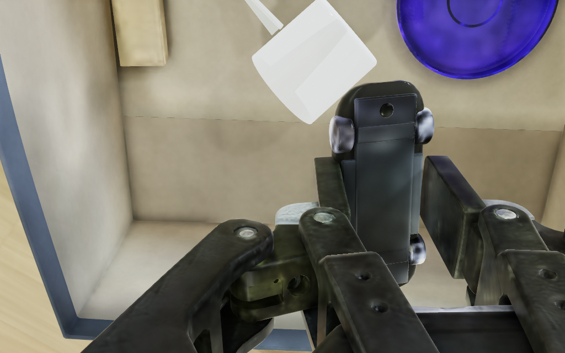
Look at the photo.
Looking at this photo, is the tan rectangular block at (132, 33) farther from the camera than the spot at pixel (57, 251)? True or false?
true
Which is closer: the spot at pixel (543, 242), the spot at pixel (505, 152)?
the spot at pixel (543, 242)
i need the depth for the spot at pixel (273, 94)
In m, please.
0.32 meters
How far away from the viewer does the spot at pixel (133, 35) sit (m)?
0.29 meters
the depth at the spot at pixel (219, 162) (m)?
0.33 meters
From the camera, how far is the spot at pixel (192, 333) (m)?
0.10 meters
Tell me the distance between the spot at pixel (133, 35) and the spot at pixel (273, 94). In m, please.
0.08 meters
